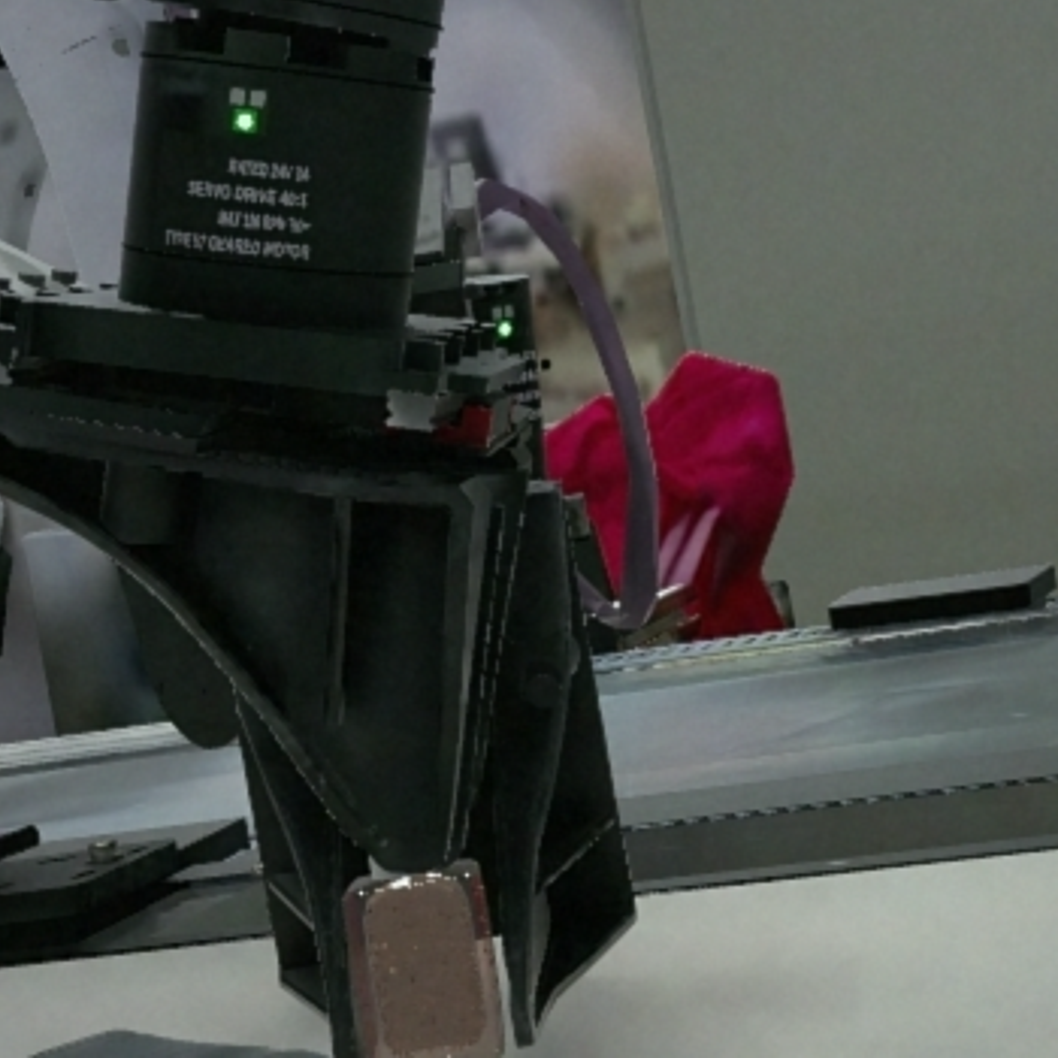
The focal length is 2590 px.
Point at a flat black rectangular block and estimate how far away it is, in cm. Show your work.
Position in the image: (1014, 597)
Endpoints: (828, 612), (1057, 584)
Span in the image = sqrt((1057 - 828)^2 + (612 - 584)^2) = 231 px
Real span: about 11.2 cm
Depth = focal length * real span / span in the image = 2590 * 11.2 / 231 = 125.6 cm
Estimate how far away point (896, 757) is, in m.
0.96
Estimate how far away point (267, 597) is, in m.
0.49
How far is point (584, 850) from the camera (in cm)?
57.4
